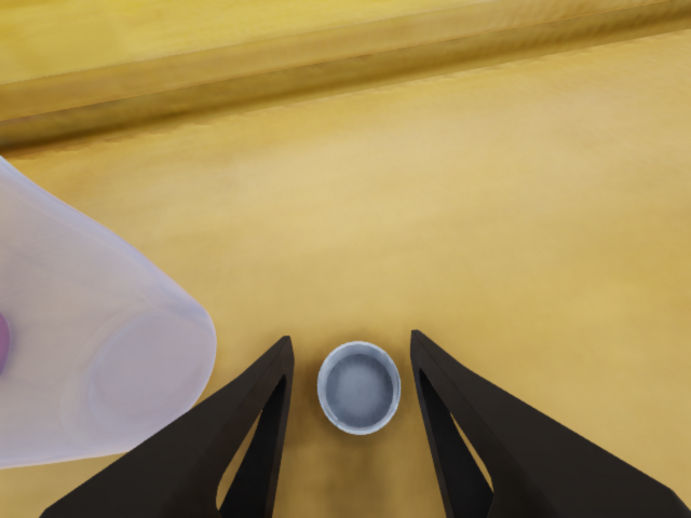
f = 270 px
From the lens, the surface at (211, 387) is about 12.4 centimetres away.
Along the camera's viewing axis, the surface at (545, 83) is 24.3 centimetres out.
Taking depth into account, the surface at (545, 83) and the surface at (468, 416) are 30.3 centimetres apart.
